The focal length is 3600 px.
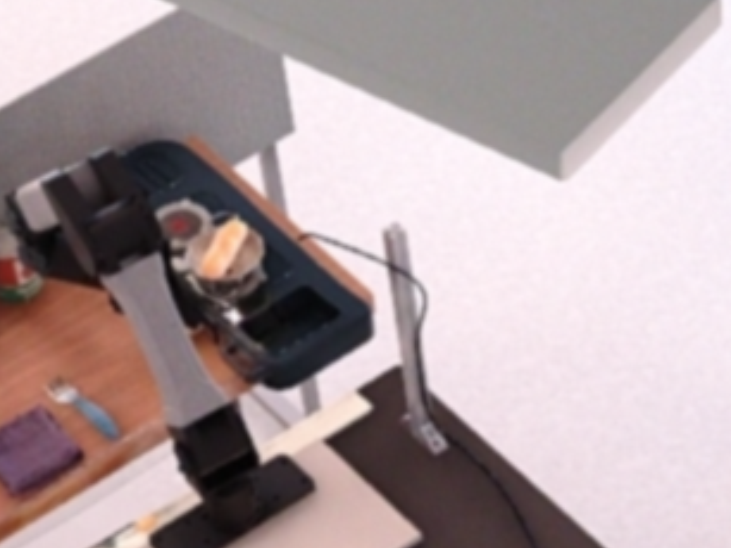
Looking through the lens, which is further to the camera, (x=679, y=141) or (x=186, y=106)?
(x=679, y=141)

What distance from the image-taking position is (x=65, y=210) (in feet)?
13.319

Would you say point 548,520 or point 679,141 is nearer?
point 548,520

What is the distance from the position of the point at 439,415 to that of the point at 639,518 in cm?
86.4

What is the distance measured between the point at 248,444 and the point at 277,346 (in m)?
0.273

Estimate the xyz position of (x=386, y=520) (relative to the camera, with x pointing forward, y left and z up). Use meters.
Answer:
(4.174, -0.025, -0.286)

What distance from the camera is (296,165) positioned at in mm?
5681

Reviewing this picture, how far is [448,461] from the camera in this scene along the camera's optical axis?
4243 millimetres

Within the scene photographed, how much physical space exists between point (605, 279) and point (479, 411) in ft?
1.042

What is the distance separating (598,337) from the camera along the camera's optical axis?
534.5cm

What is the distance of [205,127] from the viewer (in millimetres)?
4707

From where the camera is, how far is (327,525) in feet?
13.711

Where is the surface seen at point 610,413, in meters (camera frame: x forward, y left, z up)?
(5.235, -0.357, -0.203)

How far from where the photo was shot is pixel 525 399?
207.60 inches

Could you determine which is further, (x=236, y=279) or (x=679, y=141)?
(x=679, y=141)

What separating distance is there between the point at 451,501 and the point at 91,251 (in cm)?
52.4

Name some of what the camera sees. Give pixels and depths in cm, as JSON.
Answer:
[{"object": "purple cloth", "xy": [51, 451], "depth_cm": 429.4}]

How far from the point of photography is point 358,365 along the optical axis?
5.358m
